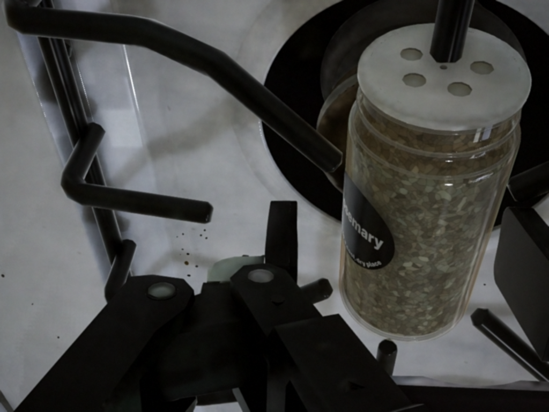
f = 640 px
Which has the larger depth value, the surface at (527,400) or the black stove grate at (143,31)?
The black stove grate at (143,31), it's more distant.
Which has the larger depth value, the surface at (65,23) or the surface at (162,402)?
The surface at (65,23), it's more distant.
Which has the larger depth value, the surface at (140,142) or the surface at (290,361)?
The surface at (140,142), it's more distant.
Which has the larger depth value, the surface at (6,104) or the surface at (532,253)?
The surface at (6,104), it's more distant.
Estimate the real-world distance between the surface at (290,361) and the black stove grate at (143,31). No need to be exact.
I get 9 centimetres.
